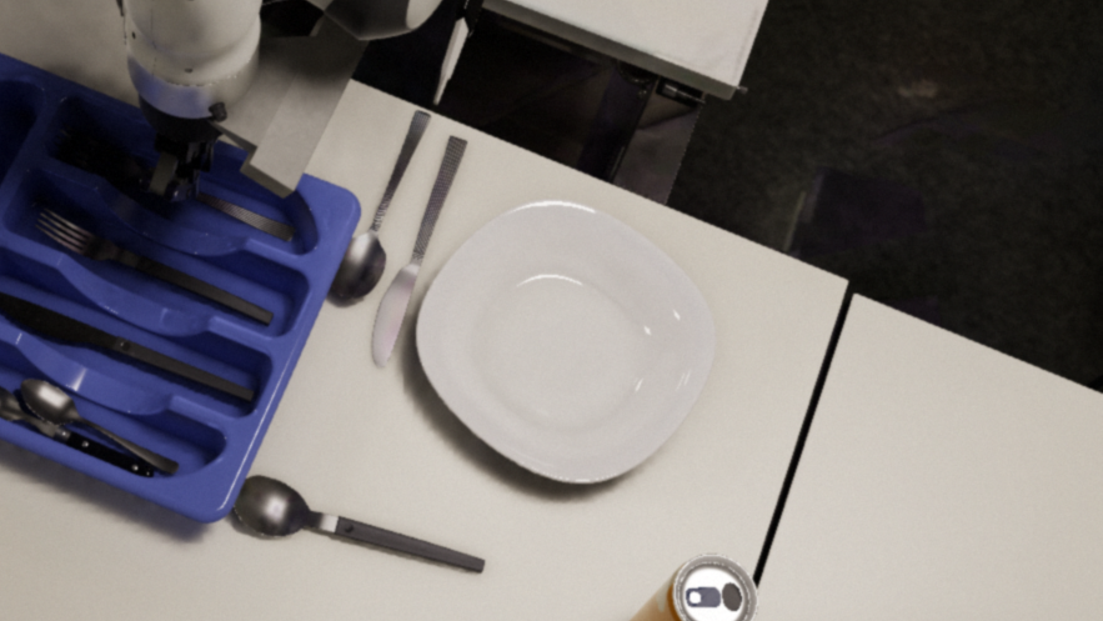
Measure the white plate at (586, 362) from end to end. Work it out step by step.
Physical span ~ 21.2 cm
Edges: (454, 251), (677, 429)
Span in pixels = sqrt((677 - 454)**2 + (429 - 251)**2) = 285 px
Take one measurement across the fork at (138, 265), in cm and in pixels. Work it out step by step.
Physical span ~ 19.6 cm
Edges: (37, 219), (268, 325)
Span in pixels = sqrt((268 - 37)**2 + (325 - 219)**2) = 254 px
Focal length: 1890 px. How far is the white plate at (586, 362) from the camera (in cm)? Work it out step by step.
Depth = focal length * physical span / span in pixels = 1890 * 21.2 / 285 = 140.6 cm
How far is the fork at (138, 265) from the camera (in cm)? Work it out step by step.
Depth = focal length * physical span / span in pixels = 1890 * 19.6 / 254 = 145.8 cm
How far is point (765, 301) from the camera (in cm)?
148.4
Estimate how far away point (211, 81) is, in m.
1.22
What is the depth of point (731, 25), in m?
1.57
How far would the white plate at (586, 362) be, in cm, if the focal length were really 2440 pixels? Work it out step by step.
Depth = focal length * physical span / span in pixels = 2440 * 21.2 / 285 = 181.5 cm
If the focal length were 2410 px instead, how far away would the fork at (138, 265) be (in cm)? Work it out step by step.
Depth = focal length * physical span / span in pixels = 2410 * 19.6 / 254 = 186.0 cm
